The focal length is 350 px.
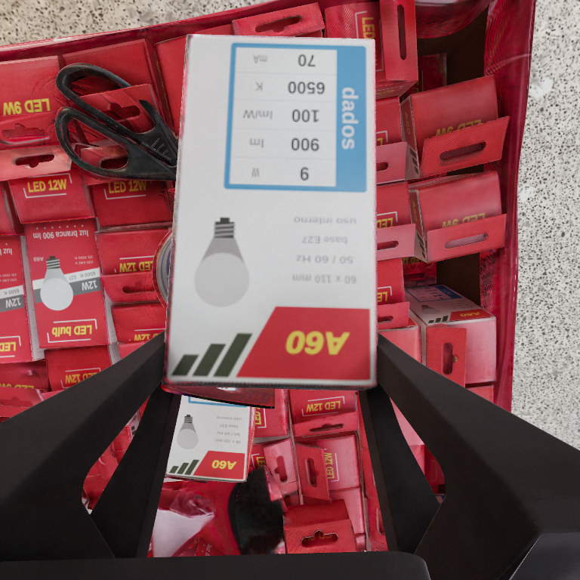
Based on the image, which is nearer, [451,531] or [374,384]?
[451,531]

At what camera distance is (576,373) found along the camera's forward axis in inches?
52.28

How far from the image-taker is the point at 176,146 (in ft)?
0.80

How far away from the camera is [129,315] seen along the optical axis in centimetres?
28.7

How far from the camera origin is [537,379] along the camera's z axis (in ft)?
4.38

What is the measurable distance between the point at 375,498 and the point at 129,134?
0.37 meters

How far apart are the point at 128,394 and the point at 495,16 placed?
0.33 m

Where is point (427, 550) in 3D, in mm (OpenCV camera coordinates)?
(27, 52, 69)

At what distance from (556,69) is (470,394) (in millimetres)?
1497

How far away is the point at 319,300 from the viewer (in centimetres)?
9.7

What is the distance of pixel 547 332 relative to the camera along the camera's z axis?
1.29 meters

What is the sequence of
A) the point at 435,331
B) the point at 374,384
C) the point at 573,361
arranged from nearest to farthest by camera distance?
the point at 374,384 < the point at 435,331 < the point at 573,361

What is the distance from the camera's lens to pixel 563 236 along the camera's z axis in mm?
1216

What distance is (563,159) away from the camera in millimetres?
1160

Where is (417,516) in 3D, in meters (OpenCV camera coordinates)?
(0.032, 0.057, 0.088)

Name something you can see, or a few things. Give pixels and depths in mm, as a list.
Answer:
- box (243, 245): 99 mm
- black handled scissors (158, 139): 238 mm

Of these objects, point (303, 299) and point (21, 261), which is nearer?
point (303, 299)

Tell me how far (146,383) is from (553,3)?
5.161ft
